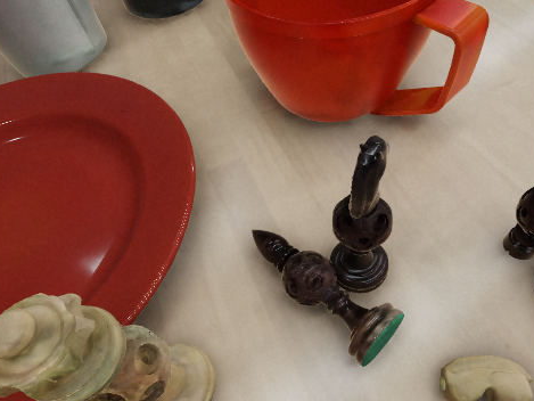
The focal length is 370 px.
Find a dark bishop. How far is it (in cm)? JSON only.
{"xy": [371, 328], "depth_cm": 15.1}
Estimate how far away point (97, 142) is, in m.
0.27
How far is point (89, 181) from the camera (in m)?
0.25
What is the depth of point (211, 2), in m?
0.36
